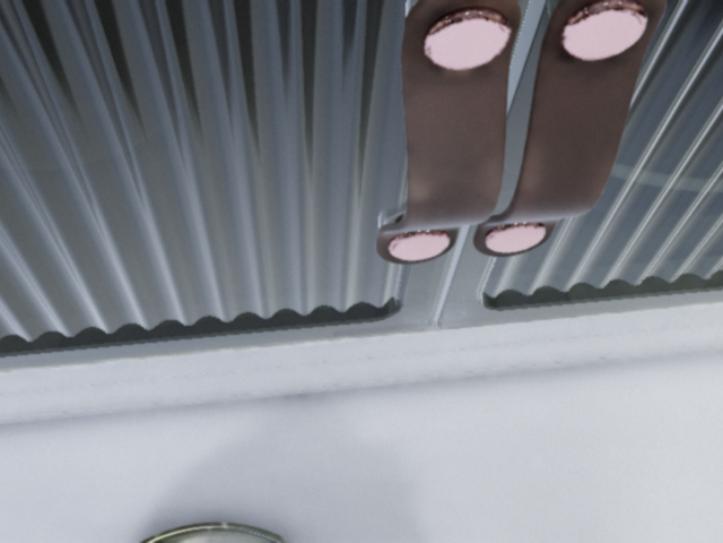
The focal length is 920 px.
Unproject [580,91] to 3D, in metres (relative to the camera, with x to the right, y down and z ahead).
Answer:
(0.041, -0.034, 0.173)

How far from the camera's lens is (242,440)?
0.317 meters

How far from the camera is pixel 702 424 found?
1.079 ft

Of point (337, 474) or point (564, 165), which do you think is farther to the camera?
point (337, 474)

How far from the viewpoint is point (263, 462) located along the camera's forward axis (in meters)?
0.315

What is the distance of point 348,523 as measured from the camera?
307 millimetres

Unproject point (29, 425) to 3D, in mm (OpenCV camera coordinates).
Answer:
(-114, 53, 316)

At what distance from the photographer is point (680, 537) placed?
0.311 metres

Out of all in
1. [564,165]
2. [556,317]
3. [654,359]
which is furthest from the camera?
[654,359]

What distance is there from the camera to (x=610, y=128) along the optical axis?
17.8 centimetres

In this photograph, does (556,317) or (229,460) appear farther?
(229,460)

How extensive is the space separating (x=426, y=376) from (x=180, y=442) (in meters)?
0.088

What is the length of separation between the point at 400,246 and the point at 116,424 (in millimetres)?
145

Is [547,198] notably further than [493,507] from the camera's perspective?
No

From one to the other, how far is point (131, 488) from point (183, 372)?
0.157ft

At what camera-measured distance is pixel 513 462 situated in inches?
12.57

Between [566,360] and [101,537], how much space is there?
0.558 feet

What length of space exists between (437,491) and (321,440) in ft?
0.142

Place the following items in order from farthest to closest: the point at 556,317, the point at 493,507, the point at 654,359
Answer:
the point at 654,359 → the point at 493,507 → the point at 556,317

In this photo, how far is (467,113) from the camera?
172mm

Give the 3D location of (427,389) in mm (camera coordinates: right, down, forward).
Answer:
(24, 42, 329)

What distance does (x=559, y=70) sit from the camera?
6.66 inches

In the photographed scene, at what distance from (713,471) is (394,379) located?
0.378 feet
